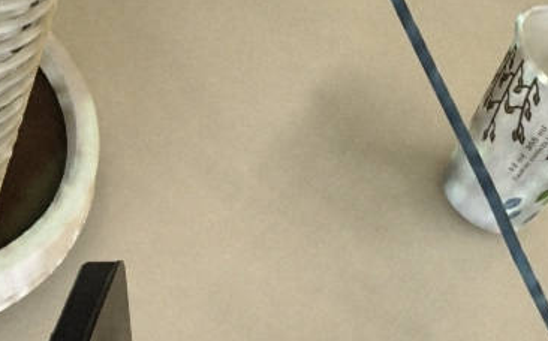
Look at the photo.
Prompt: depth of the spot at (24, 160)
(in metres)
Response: I'd say 0.517 metres.

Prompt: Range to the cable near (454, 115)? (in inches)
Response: 20.5 inches from the camera.

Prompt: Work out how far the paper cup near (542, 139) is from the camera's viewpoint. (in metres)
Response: About 0.582 metres.

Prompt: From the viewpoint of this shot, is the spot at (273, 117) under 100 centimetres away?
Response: Yes

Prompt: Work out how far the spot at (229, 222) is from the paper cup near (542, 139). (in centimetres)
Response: Roughly 16.9 centimetres.

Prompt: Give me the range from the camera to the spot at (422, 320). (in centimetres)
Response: Its depth is about 57.6 centimetres.

